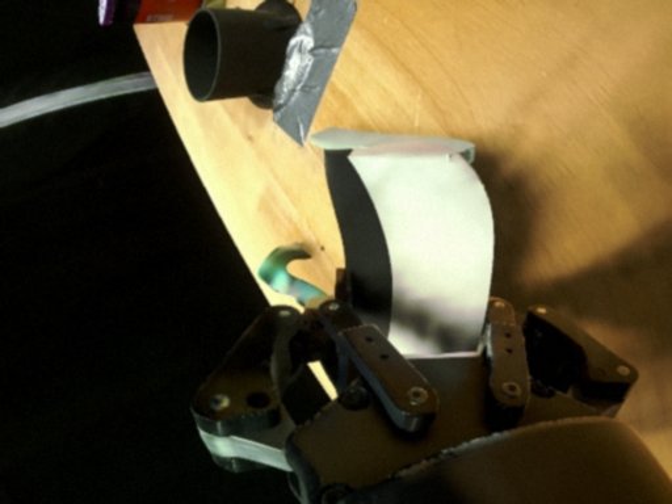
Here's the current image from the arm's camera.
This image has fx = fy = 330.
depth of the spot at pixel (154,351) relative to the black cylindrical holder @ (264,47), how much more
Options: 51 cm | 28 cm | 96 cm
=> 28 cm
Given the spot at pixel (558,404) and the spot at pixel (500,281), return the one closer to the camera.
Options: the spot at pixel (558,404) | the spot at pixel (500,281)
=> the spot at pixel (558,404)
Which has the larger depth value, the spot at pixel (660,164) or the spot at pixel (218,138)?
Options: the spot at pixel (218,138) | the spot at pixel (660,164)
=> the spot at pixel (218,138)
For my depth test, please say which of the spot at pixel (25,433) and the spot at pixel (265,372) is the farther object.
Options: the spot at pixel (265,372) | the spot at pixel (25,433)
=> the spot at pixel (25,433)
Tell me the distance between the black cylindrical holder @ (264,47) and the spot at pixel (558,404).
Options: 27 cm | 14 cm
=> 27 cm
